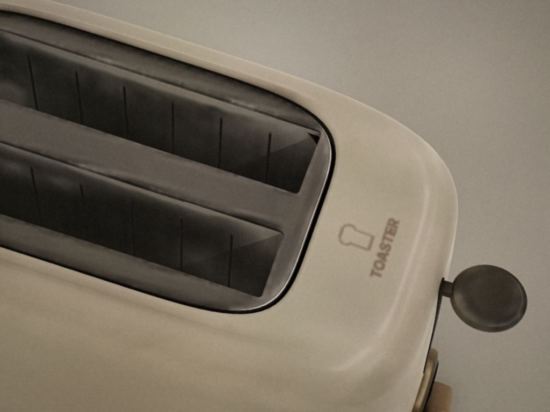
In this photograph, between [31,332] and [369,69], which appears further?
[369,69]

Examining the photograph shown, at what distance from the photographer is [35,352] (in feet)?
1.764

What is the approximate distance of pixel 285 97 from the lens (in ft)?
1.801

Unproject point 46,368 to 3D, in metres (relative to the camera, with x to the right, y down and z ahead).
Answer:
(-0.080, 0.057, 0.546)

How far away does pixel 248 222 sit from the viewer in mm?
529

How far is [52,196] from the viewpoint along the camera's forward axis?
0.564 m

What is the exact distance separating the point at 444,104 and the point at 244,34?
0.102m

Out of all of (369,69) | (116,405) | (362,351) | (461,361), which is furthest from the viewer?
(369,69)

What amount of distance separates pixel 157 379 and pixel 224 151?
0.099 metres

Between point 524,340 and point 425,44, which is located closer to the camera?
point 524,340

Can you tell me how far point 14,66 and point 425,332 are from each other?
18.2cm

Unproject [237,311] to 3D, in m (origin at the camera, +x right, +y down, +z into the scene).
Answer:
(-0.012, 0.035, 0.513)

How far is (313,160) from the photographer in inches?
21.25

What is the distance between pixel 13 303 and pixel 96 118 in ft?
0.331

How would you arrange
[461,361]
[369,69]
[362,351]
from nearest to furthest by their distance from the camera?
[362,351], [461,361], [369,69]

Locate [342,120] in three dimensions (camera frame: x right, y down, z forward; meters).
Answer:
(0.024, -0.030, 0.545)

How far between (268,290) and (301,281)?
11 mm

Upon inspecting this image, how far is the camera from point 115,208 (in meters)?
0.555

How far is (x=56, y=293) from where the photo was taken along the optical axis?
1.685ft

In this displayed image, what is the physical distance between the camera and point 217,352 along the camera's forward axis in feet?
1.667

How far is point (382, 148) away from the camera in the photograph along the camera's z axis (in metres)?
0.541

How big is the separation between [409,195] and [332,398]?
0.076 m

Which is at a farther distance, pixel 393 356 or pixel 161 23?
pixel 161 23
